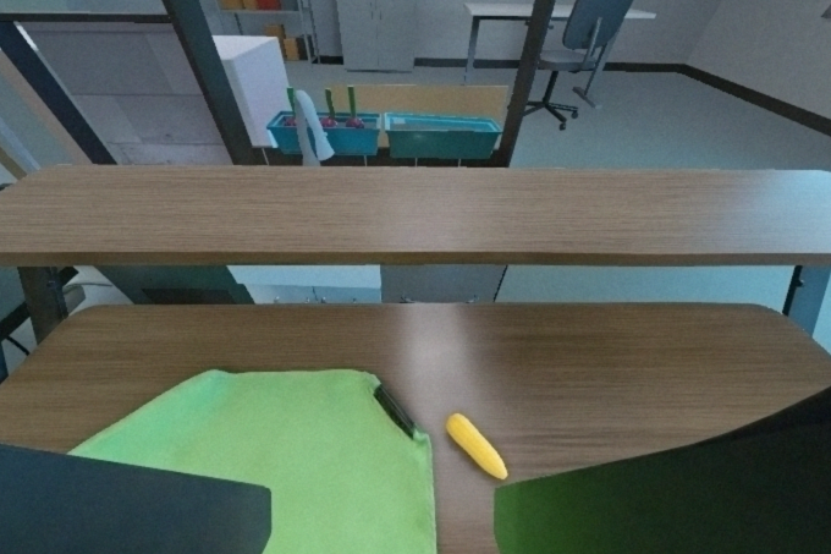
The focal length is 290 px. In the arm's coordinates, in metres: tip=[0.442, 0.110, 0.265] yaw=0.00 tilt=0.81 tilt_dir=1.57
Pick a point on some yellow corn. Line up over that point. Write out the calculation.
Yellow corn: pixel (477, 443)
Spot straight below the gripper: (393, 534)
Error right in the image ≈ 0.062 m
Error up in the image ≈ 0.051 m
Image right, in the arm's axes = (cos(yaw), sin(yaw)) = (cos(0.00), sin(0.00)) = (1.000, 0.000)
Image up, in the arm's axes = (-sin(yaw), cos(yaw)) = (0.000, 1.000)
Move = error right * image right + error up * image up = 0.062 * (1.000, 0.000) + 0.051 * (0.000, 1.000) = (0.062, 0.051) m
Target = tip + move = (0.442, 0.110) + (0.062, 0.051) = (0.504, 0.161) m
Distance to move = sqrt(0.062^2 + 0.051^2) = 0.080 m
Lined up before the move (within 0.02 m)? 0.080 >= 0.02, so no
